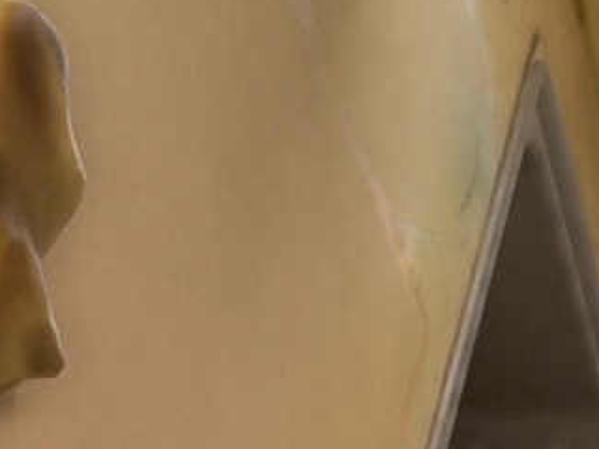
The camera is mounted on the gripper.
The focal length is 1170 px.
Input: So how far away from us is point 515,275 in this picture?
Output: 729 millimetres
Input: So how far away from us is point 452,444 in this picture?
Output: 877 millimetres
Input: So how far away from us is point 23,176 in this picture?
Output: 228 millimetres
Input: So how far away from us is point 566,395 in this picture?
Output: 825 millimetres
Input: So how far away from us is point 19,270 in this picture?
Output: 224 millimetres
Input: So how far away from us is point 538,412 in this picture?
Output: 847 millimetres
